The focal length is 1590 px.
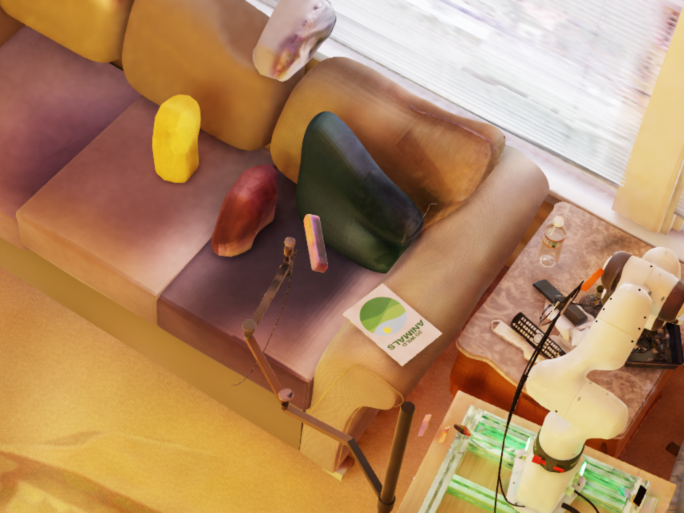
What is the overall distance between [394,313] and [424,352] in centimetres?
13.4

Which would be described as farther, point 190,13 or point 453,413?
point 190,13

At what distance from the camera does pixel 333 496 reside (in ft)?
15.736

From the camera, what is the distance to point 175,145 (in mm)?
4721

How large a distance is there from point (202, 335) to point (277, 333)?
0.223 meters

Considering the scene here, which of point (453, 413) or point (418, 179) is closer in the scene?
point (453, 413)

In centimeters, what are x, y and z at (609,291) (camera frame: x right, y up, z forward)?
(64.0, -8.4, 381.1)

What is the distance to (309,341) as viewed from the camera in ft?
14.997

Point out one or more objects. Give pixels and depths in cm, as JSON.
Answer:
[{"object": "green pillow", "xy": [360, 191], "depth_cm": 442.5}, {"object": "clear plastic water bottle", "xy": [556, 237], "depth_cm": 453.1}, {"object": "yellow pillow", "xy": [182, 145], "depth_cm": 472.5}]

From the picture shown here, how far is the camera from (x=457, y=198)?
14.943ft

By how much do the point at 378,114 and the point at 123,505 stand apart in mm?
1382

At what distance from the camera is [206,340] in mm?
4627

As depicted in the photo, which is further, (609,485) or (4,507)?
(4,507)

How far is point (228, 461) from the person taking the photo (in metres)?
4.843

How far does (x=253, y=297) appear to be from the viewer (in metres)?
4.645

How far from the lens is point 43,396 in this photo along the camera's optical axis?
493.5 centimetres

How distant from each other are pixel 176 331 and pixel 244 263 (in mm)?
286

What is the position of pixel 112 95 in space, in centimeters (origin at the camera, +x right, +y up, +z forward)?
(-73.6, 51.6, 511.2)
